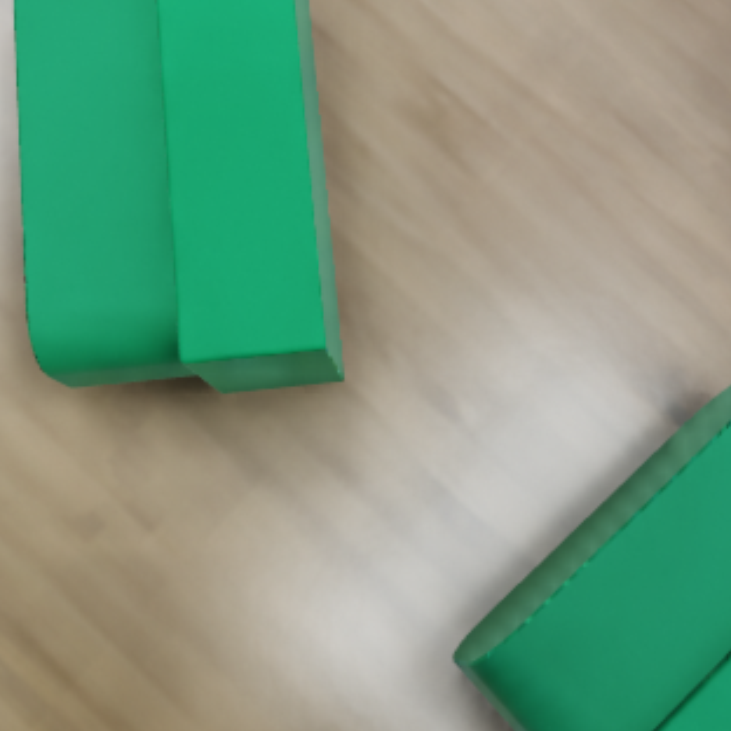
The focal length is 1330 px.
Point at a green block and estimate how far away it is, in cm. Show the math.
Pixel: (115, 207)
Endpoints: (21, 168), (320, 140)
Size in the image = sqrt((320 - 21)**2 + (168 - 140)**2) = 300 px
Real size ~ 4.1 cm
Depth = focal length * real size / size in the image = 1330 * 4.1 / 300 = 18.2 cm
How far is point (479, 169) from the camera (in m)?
0.212
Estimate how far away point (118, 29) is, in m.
0.182
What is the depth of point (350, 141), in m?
0.212
